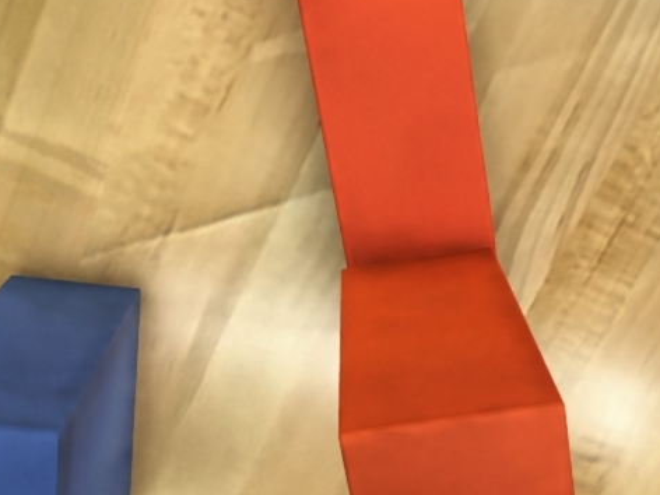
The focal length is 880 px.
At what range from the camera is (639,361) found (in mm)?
266

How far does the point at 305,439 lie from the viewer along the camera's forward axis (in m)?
0.278

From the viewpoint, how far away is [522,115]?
0.786 ft

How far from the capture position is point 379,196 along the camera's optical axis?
0.209 meters

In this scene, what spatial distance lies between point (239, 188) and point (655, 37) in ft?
0.397

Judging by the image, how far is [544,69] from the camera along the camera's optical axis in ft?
0.771

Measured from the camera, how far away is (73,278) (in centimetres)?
26.0

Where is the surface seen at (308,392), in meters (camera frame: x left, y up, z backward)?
(0.006, -0.044, -0.272)

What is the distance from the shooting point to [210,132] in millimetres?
243

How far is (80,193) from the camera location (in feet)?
0.821

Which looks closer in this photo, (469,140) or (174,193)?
(469,140)

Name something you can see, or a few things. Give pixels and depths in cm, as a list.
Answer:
- upright red block (463, 372): 15.7 cm

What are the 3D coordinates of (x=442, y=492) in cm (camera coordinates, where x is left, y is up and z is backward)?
(-1.9, -4.1, -14.8)

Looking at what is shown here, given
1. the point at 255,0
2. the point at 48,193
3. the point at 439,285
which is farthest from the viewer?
the point at 48,193

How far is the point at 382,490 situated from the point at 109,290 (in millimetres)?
131

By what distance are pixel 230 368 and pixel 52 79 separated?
98 mm

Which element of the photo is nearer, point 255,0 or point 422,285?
point 422,285

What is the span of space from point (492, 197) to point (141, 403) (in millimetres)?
123
